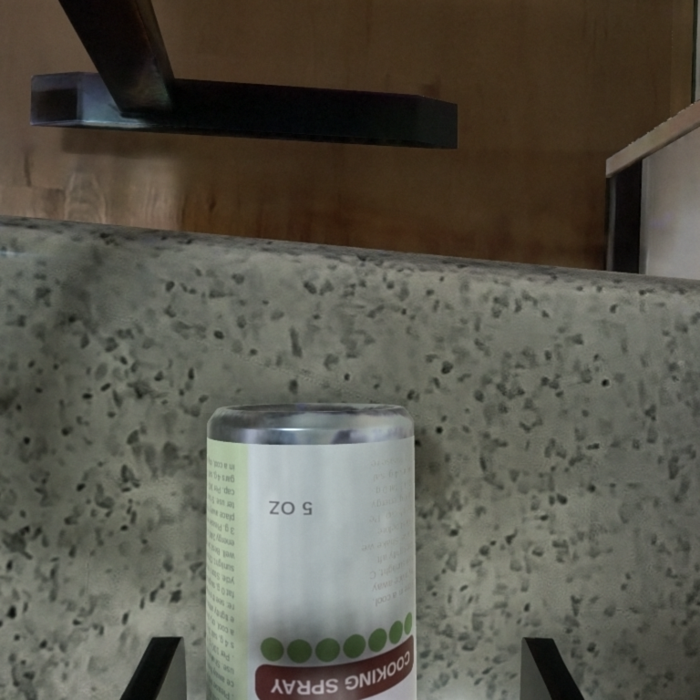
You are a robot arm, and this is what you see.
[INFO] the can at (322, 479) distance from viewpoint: 134mm
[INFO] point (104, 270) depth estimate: 180mm
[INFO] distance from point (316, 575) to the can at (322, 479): 20mm
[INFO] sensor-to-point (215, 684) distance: 143mm
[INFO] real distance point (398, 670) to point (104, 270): 132mm
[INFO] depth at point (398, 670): 142mm
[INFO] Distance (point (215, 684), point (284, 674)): 21mm
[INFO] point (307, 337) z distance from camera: 188mm
